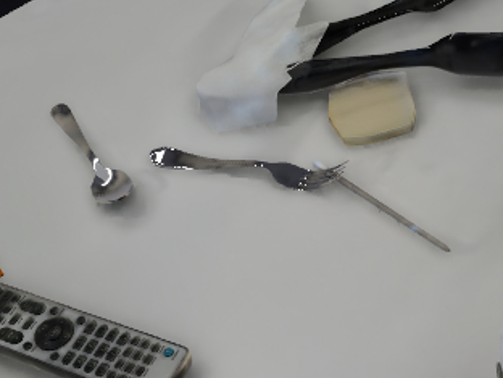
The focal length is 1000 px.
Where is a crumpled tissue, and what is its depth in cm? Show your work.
Pixel: (278, 41)
Edge pixels: (211, 127), (303, 25)
Apparent span = sqrt((303 - 211)**2 + (127 - 25)**2) = 137 px
Physical span ~ 11.7 cm
Distance from the camera = focal length * physical span / apparent span = 1000 * 11.7 / 137 = 85.4 cm
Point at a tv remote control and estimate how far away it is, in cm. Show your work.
Pixel: (144, 357)
Edge pixels: (52, 374), (75, 308)
Apparent span = sqrt((75 - 52)**2 + (374 - 308)**2) = 70 px
Physical span ~ 5.3 cm
Distance from the camera = focal length * physical span / apparent span = 1000 * 5.3 / 70 = 75.7 cm
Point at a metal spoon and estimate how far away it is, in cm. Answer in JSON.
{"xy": [110, 180], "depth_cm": 83.9}
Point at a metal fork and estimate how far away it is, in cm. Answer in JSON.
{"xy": [282, 168], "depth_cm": 80.7}
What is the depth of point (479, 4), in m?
0.91
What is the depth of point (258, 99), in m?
0.84
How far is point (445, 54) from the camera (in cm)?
82.2
